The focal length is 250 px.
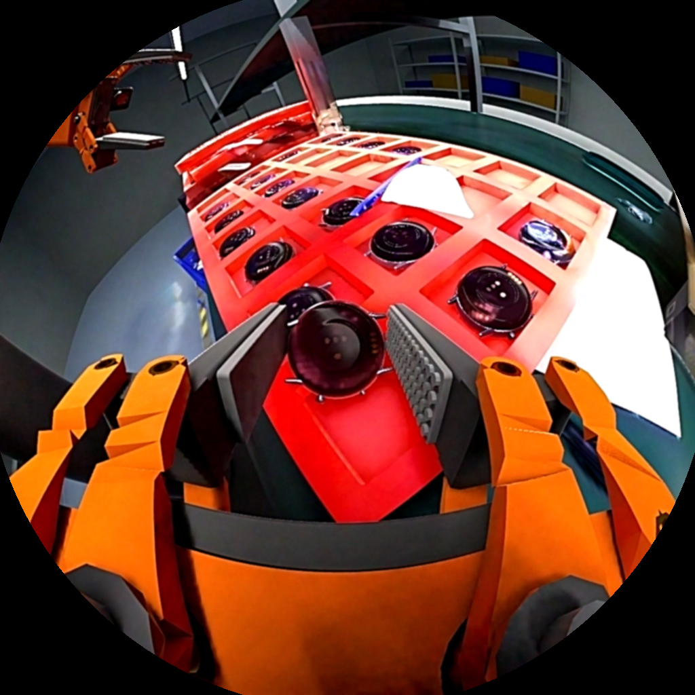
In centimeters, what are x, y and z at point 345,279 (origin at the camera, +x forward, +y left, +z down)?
(15.3, 0.1, -4.2)

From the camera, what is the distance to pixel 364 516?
80 mm

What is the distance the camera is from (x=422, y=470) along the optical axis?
8.3cm

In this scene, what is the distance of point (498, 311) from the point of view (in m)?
0.104

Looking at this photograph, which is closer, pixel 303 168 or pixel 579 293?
pixel 579 293

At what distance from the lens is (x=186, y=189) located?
34.5 cm

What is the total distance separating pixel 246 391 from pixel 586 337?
0.584 feet

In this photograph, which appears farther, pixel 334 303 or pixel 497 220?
pixel 497 220

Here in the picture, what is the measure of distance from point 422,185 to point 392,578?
0.217m

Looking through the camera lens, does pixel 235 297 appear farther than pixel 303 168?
No

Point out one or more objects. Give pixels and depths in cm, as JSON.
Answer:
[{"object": "white tissue", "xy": [412, 192], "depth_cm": 16.3}, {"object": "red tray", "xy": [281, 115], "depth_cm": 34.3}, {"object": "post", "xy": [316, 88], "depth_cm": 28.5}]

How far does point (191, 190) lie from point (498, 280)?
52.2cm

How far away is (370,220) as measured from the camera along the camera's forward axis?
0.160 metres

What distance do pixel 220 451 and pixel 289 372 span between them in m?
0.073

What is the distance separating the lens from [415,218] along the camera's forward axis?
168 millimetres

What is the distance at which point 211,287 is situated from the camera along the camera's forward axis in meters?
0.175

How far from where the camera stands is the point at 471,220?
0.450 ft

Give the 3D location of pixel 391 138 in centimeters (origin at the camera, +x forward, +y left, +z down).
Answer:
(27.8, -6.6, -31.1)
